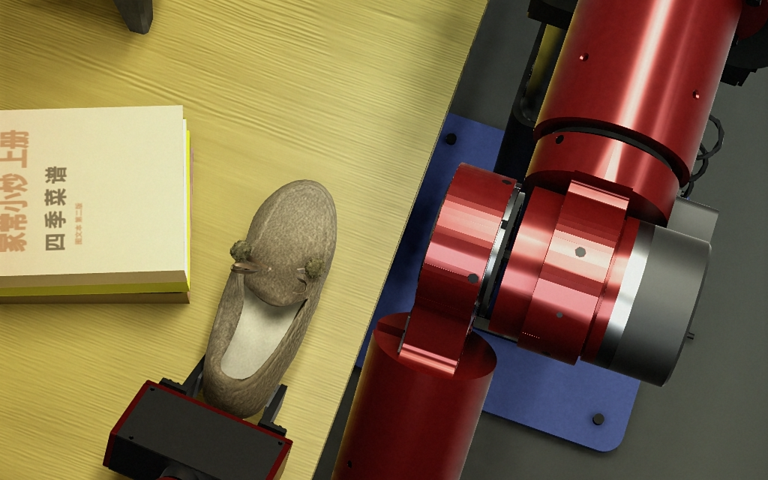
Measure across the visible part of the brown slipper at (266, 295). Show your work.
True size ≈ 9.1 cm
Endpoints: (226, 282), (314, 312)
Size in pixels = √((314 - 226)² + (312 - 282)²) = 93 px
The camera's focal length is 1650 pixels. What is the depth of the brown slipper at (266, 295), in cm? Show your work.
Distance = focal length × true size / size in pixels = 1650 × 9.1 / 93 = 161.5 cm
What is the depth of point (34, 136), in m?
1.594
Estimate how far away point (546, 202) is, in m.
1.034
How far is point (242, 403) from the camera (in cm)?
154.4
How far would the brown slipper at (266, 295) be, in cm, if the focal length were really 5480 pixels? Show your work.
Distance = focal length × true size / size in pixels = 5480 × 9.1 / 93 = 536.2 cm
